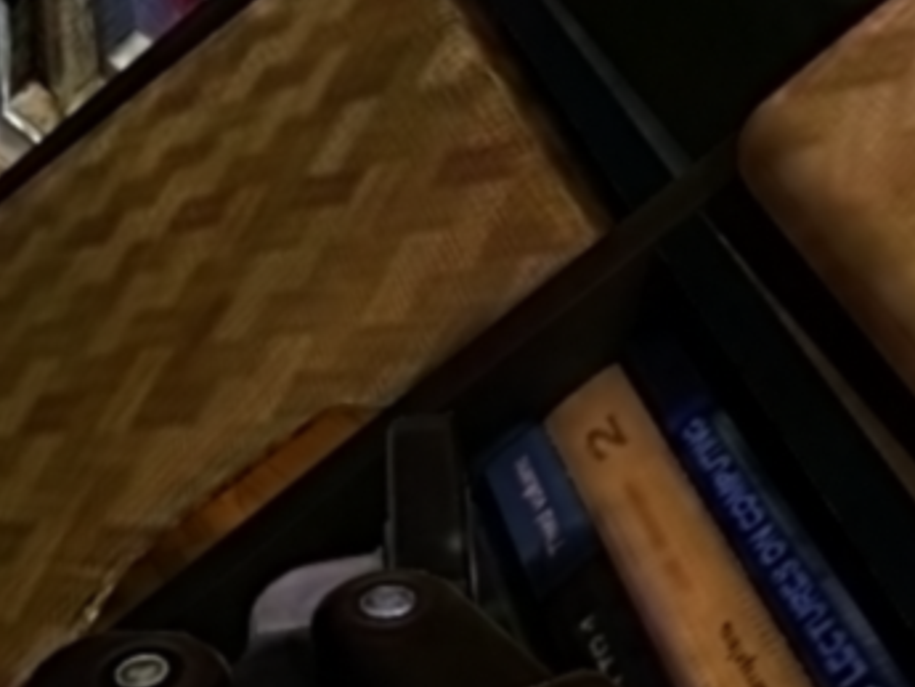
Q: Self-check: in my camera frame, up or down to aim at the tan book at [656, 507]?
A: up B: down
A: B
Q: Would the gripper have to move left or right to meet the spot at pixel [91, 444]?
A: left B: right
A: A
Q: Would a 10 centimetres advance of the TCP along its approach vector fall short of the spot at pixel [537, 587]?
A: No B: Yes
A: B
Q: Along the gripper's pointing direction, how far is the fingertip plane from the tan book at [656, 507]?
A: 21 centimetres B: 34 centimetres
A: A
Q: The distance from the gripper fingertips to the spot at pixel [306, 240] is what?
A: 87 centimetres B: 40 centimetres
A: B
Q: depth from camera for the spot at pixel [91, 444]
A: 33 centimetres B: 20 centimetres C: 56 centimetres
A: C
Q: In the gripper's own coordinates, how far up or down is the spot at pixel [537, 587] from its approach axis?
A: down 14 centimetres B: up 14 centimetres
A: A
